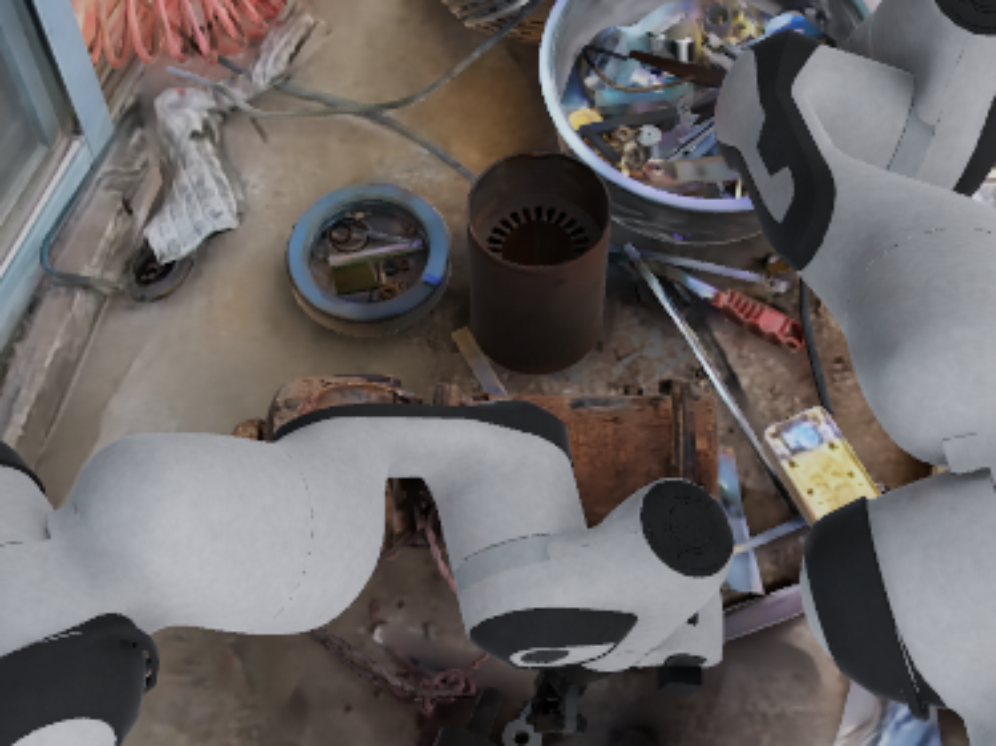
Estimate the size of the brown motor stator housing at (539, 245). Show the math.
True span ~ 22.1 cm
Opposite edges: (539, 149), (539, 373)
Apparent span = 373 - 149 = 224 px
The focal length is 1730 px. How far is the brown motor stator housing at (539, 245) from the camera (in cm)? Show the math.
Depth = focal length * true span / apparent span = 1730 * 22.1 / 224 = 170.7 cm
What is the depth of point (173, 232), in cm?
178.2
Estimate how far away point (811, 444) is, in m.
1.561
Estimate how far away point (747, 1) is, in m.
1.774
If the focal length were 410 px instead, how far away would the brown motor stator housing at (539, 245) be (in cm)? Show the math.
Depth = focal length * true span / apparent span = 410 * 22.1 / 224 = 40.5 cm
